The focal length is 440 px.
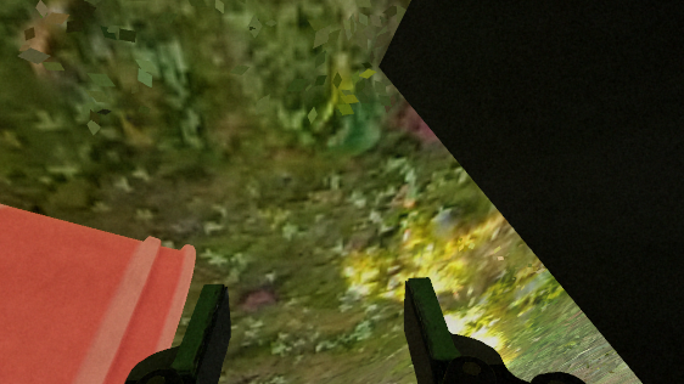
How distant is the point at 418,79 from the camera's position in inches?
13.46

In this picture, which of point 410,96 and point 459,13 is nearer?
point 459,13

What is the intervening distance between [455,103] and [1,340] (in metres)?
0.333

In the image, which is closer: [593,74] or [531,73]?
[593,74]

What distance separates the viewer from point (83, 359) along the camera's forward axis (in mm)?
281

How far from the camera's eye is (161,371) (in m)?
0.110

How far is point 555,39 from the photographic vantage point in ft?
0.806

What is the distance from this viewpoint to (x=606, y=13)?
223 millimetres

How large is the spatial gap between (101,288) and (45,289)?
3.4cm

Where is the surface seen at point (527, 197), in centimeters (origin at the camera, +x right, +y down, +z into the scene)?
(10.7, 0.3, 25.6)

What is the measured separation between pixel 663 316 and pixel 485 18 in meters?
0.198

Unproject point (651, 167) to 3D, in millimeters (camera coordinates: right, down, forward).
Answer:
(141, -11, 203)

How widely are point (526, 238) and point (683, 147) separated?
8.8 centimetres

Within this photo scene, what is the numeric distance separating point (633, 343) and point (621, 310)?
0.015 meters

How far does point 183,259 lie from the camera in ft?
1.246

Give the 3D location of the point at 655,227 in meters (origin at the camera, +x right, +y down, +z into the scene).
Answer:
(0.141, 0.016, 0.201)

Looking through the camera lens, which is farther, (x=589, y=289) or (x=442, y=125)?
(x=442, y=125)

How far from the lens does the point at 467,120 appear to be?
0.297 metres

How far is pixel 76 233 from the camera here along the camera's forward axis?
352mm

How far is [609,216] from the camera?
0.714ft

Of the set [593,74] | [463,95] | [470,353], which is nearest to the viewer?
[470,353]

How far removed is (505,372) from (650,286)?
0.130 meters

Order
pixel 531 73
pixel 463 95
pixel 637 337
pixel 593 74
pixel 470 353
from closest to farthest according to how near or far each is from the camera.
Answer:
pixel 470 353, pixel 637 337, pixel 593 74, pixel 531 73, pixel 463 95
